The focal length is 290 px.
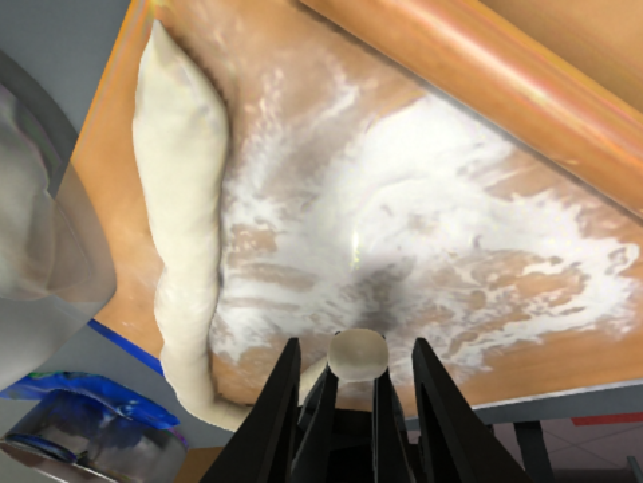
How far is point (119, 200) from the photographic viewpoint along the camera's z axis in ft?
0.668

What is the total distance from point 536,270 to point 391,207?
3.37 inches

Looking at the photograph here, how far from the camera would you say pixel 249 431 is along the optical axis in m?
0.078

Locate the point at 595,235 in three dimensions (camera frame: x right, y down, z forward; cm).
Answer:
(13.1, -0.3, 13.0)

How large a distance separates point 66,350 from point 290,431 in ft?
1.626

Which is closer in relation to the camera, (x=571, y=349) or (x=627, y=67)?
(x=627, y=67)

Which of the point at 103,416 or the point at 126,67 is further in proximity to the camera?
the point at 103,416

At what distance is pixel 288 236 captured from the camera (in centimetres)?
18.4

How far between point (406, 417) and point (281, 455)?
232 mm

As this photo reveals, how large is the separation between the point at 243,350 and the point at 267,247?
13.9cm

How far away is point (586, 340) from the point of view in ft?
0.552

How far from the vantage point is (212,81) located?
139 millimetres

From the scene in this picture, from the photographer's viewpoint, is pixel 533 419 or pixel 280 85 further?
pixel 533 419

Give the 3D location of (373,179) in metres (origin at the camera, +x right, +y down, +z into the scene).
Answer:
(0.026, -0.031, 0.146)

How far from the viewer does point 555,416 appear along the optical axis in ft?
0.803

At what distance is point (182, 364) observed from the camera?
274 mm

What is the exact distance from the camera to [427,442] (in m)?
0.097
